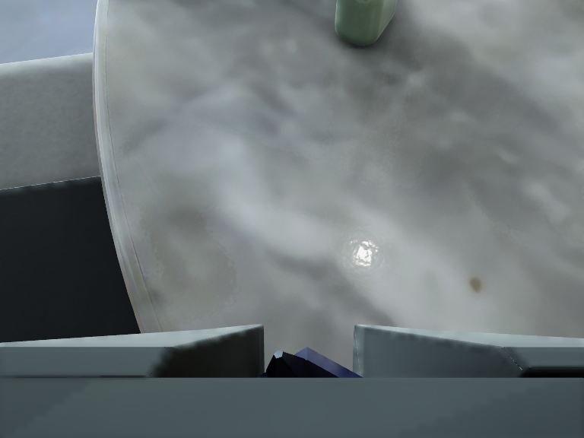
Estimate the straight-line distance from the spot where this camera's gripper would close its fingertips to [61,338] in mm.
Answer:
230

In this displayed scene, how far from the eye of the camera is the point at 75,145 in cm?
36.8

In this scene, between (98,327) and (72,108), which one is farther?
(72,108)

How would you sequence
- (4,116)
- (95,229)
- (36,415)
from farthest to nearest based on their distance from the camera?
1. (4,116)
2. (95,229)
3. (36,415)

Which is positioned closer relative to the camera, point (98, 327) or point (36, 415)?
point (36, 415)

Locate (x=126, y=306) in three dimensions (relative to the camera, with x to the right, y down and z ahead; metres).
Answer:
(-0.096, 0.051, 0.309)

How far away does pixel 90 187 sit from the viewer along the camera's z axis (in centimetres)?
34.5

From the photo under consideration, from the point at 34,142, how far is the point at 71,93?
0.05m

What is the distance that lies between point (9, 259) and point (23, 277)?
0.02 m

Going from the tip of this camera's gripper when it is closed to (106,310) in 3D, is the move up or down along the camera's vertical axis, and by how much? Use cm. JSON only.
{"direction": "down", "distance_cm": 2.3}

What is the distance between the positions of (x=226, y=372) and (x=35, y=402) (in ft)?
0.10

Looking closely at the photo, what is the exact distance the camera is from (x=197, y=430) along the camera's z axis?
3.4 centimetres

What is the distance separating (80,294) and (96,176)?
0.09 meters

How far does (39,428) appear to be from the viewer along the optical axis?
34 mm

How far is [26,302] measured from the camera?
311 mm

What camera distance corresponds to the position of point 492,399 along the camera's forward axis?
0.04 metres

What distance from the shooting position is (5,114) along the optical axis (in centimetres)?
38.0

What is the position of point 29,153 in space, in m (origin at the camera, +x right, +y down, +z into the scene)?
(-0.179, -0.045, 0.365)

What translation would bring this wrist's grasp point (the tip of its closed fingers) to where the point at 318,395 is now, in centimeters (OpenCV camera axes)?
(-0.2, -1.8, -8.1)

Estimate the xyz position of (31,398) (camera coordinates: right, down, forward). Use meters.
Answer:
(-0.017, 0.012, 0.036)

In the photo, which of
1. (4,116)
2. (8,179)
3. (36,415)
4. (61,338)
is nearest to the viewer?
(36,415)

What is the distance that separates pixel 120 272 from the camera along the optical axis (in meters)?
0.32

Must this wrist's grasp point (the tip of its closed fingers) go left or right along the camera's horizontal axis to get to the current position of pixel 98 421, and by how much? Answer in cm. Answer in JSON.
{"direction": "left", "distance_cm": 1.6}

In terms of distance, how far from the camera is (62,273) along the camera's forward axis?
319mm

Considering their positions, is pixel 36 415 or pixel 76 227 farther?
pixel 76 227

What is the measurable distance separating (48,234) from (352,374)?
0.940 ft
